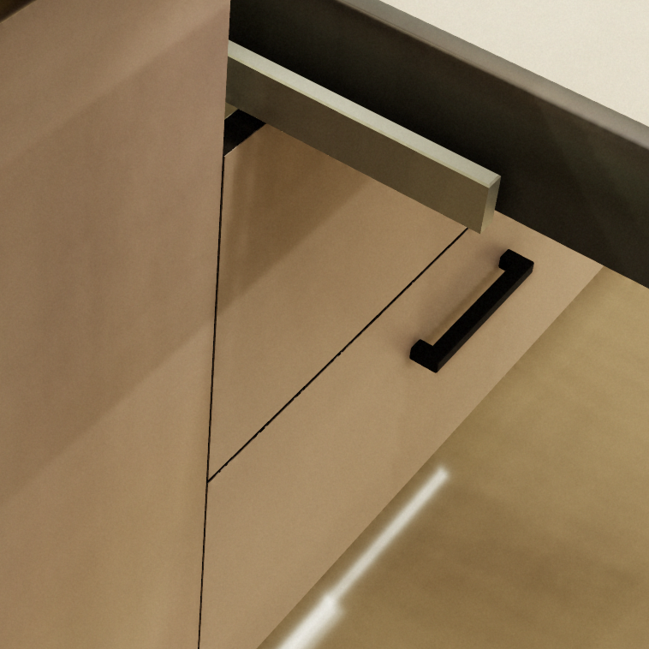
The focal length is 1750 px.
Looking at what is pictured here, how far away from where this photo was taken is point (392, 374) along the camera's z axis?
1263 millimetres

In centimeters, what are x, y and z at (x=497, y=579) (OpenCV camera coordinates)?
(14.3, 21.0, 145.9)

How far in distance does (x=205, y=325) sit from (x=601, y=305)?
806mm

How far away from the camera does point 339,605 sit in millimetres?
1428

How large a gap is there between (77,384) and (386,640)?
1.989 feet

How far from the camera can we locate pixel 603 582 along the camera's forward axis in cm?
146.6

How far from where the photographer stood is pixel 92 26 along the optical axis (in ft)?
2.396

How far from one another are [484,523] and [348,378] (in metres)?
0.355

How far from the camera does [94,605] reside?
1017 mm

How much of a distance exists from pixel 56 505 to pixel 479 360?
0.582 metres

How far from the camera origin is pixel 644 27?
0.923m

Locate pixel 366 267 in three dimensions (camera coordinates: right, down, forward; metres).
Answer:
(0.027, -0.036, 1.120)

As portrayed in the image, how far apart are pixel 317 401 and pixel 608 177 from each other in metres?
0.411

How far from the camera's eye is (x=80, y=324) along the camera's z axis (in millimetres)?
844

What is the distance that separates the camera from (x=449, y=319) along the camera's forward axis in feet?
4.310

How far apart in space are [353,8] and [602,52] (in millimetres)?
153

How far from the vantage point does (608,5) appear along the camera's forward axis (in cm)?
93.5

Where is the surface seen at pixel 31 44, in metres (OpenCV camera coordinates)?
(-0.118, -0.113, 0.700)
